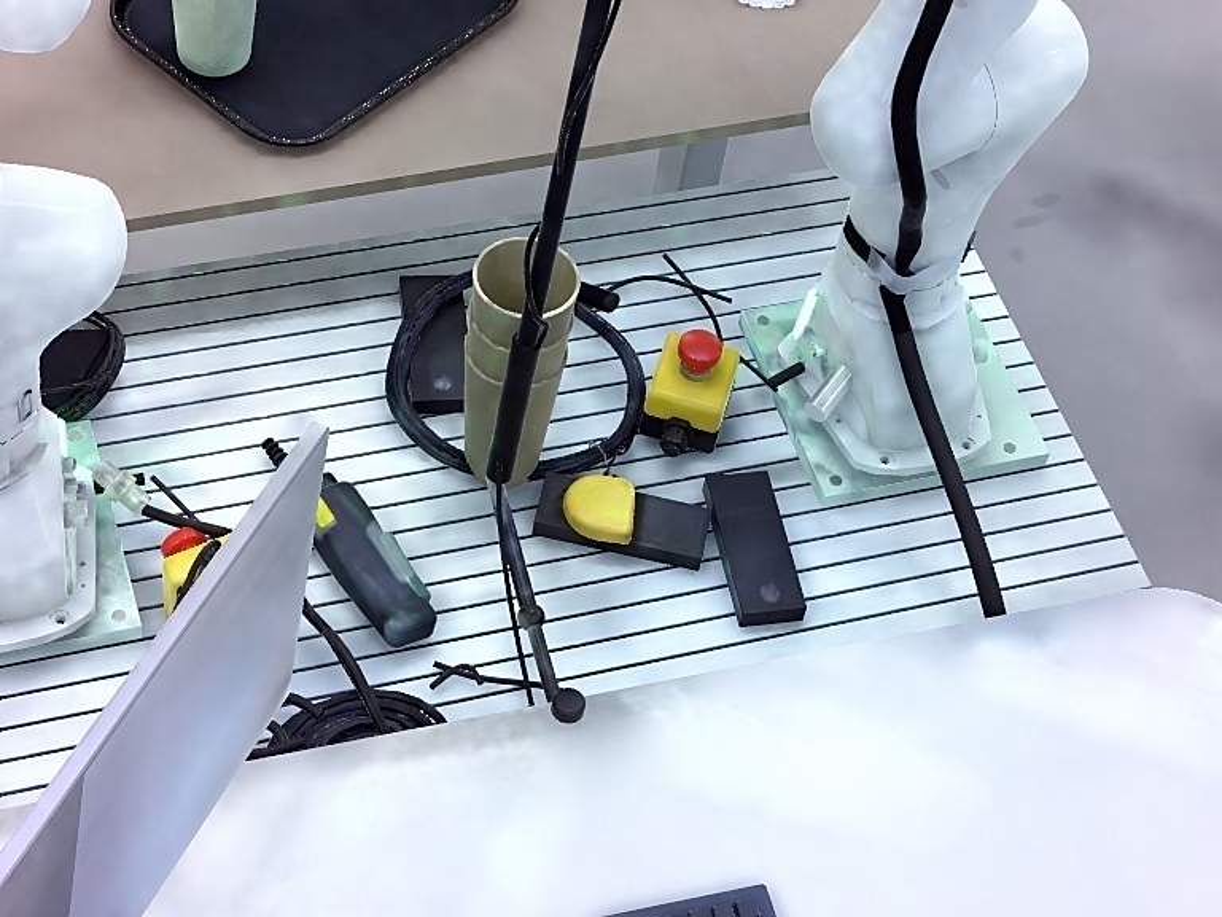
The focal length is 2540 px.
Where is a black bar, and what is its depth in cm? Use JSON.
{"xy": [753, 519], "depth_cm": 225.0}
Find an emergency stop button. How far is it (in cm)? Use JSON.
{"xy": [680, 371], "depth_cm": 229.0}
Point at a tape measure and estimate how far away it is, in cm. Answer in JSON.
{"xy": [597, 500], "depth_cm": 221.9}
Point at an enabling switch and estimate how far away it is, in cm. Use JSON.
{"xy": [385, 585], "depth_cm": 213.7}
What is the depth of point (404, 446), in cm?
228.4
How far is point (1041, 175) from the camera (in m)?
3.64
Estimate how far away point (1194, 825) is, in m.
2.07
